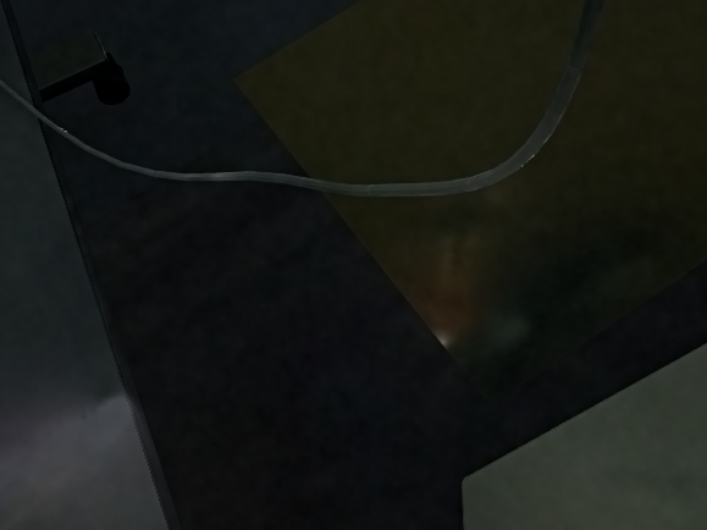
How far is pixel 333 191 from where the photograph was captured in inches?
9.39

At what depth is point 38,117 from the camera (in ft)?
1.605

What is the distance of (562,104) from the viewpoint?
160 millimetres

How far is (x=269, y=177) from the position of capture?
0.902 feet

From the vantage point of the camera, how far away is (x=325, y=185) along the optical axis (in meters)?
0.242

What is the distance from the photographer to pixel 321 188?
245 millimetres

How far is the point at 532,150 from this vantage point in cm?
16.9
